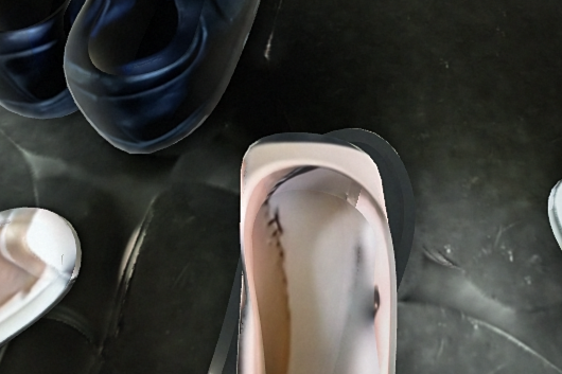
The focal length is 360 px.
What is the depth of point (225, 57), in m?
0.250
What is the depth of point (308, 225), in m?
0.206
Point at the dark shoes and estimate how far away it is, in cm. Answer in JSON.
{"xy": [132, 23], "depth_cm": 25.9}
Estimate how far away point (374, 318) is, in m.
0.183
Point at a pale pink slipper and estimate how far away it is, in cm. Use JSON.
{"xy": [344, 269], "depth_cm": 19.5}
